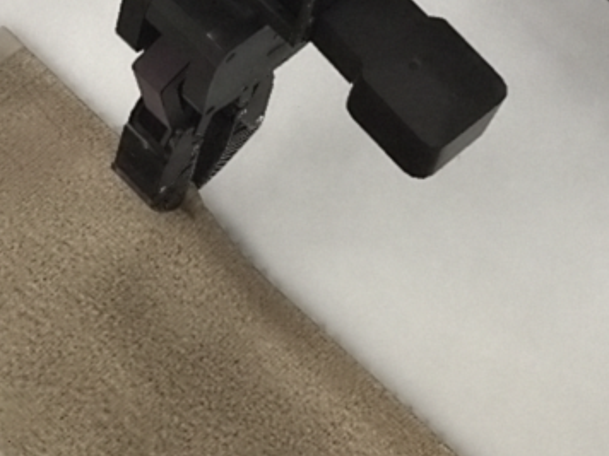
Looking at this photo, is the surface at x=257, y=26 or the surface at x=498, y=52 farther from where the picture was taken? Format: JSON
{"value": "surface at x=498, y=52"}
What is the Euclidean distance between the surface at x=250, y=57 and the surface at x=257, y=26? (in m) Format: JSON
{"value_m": 0.02}
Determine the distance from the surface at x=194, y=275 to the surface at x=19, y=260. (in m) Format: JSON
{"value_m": 0.08}
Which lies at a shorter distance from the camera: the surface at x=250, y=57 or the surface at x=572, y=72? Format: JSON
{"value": "surface at x=250, y=57"}
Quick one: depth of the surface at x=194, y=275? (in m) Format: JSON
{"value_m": 1.26}
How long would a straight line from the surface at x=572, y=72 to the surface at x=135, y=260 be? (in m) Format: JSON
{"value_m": 0.24}
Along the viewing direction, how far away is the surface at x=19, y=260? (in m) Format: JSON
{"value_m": 1.25}
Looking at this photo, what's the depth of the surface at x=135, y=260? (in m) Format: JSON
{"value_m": 1.26}
